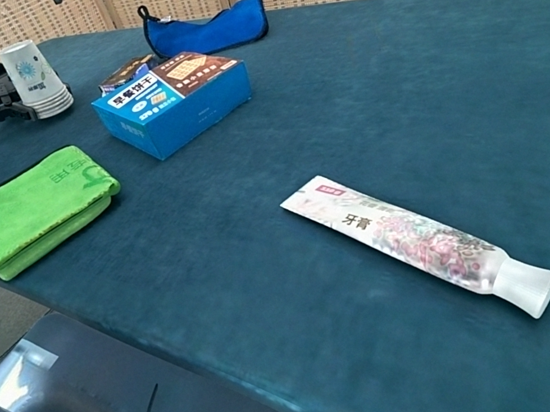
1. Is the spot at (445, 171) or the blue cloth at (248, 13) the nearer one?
It looks like the spot at (445, 171) is nearer.
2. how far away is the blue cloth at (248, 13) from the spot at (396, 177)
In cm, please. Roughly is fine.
Close to 50 centimetres.
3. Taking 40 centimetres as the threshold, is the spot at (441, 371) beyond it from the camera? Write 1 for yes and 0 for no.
0
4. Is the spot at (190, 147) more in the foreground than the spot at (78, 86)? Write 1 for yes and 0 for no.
1
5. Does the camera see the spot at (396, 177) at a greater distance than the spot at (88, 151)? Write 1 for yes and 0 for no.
0
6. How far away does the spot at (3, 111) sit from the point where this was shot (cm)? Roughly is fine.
About 54 centimetres from the camera.
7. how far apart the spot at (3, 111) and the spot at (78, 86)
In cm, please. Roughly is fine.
Looks like 16 centimetres.
